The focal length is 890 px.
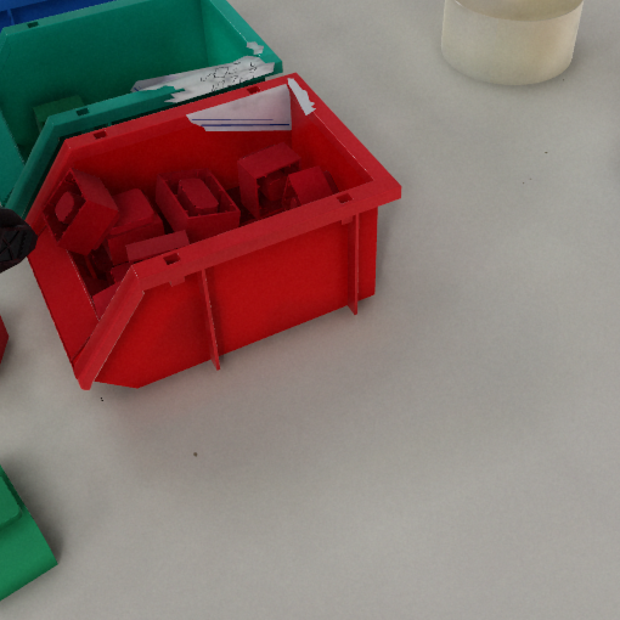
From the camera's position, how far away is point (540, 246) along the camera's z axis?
52.1 cm

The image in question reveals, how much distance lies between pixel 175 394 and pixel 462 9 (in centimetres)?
35.0

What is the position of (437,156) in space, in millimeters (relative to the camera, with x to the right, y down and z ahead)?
(84, -102, 582)

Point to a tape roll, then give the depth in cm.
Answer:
(518,18), 60.1 cm

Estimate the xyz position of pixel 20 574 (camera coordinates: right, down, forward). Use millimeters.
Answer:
(-122, 111, 382)

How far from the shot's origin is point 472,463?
1.382ft

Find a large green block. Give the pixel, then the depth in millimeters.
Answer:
(20,556), 381 millimeters

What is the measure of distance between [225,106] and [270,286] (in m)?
0.109

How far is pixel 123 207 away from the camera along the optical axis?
0.479 m

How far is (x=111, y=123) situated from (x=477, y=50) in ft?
0.919

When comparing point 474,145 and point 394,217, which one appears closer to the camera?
point 394,217

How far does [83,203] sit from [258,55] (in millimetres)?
142

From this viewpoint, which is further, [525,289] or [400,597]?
[525,289]

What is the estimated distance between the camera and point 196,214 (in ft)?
1.575

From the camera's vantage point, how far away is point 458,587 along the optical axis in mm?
380

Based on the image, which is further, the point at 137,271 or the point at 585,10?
the point at 585,10

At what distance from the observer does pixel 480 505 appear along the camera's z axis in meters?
0.406

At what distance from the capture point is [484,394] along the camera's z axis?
1.471 feet

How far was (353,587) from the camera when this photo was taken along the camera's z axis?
0.382m

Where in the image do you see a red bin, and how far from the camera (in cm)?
(272,285), 45.2 cm
